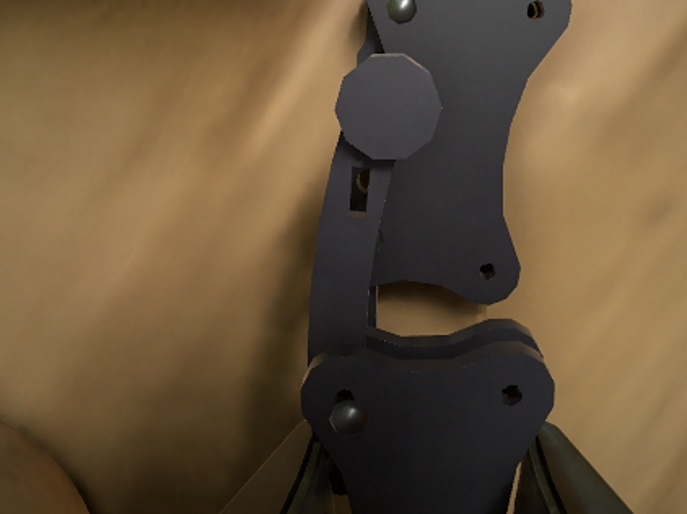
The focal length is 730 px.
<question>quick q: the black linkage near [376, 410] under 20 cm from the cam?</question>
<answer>Yes.</answer>
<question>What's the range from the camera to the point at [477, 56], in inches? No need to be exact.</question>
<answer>Approx. 4 in.</answer>
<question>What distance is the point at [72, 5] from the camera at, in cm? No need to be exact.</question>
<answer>Approx. 11 cm.</answer>
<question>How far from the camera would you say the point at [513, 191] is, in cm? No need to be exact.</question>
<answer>Approx. 12 cm.</answer>
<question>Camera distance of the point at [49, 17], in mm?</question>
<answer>Approx. 116 mm.</answer>
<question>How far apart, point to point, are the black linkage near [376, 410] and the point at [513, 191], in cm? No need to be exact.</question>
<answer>Approx. 5 cm.</answer>
